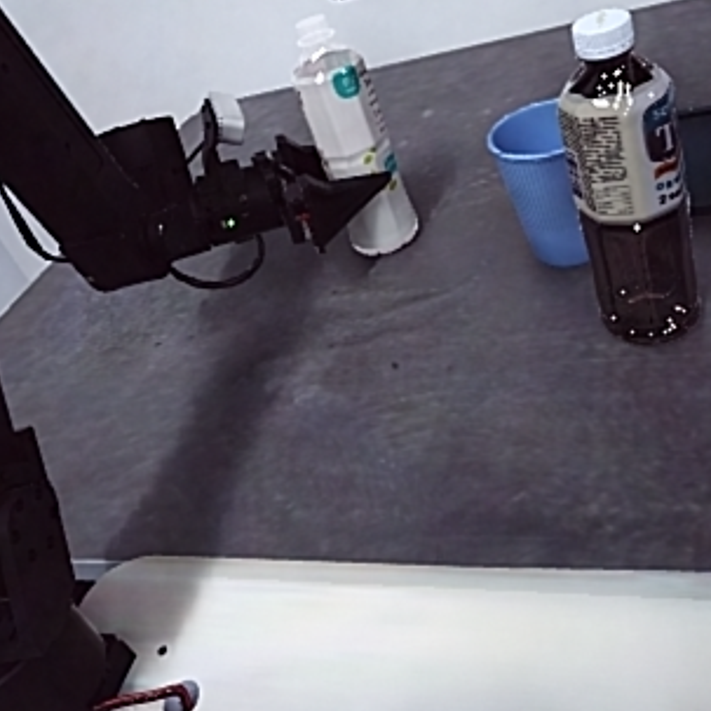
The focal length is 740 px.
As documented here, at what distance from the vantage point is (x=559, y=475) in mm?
428

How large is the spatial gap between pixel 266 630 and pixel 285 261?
1.192 ft

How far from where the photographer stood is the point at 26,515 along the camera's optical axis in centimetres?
36.3

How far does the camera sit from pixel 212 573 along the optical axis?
46.3 centimetres

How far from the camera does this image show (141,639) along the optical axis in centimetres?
44.6

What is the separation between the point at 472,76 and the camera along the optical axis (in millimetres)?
877

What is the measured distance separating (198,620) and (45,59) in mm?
1034

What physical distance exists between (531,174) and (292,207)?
18.2 cm

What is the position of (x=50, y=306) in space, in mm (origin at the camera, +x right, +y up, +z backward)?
(-318, 58, -794)

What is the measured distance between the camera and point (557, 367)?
0.486 m

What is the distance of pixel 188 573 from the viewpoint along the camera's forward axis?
1.540 ft

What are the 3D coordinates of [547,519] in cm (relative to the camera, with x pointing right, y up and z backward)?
(10.4, -8.4, -41.2)

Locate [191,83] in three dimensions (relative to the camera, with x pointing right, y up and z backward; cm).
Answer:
(-25.7, 43.0, -111.7)

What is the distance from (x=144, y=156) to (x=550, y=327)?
13.09 inches

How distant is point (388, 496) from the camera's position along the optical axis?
46.1 cm

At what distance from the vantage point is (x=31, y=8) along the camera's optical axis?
3.595 feet

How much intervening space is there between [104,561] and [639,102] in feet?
1.391

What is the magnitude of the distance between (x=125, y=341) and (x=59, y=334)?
0.309 ft
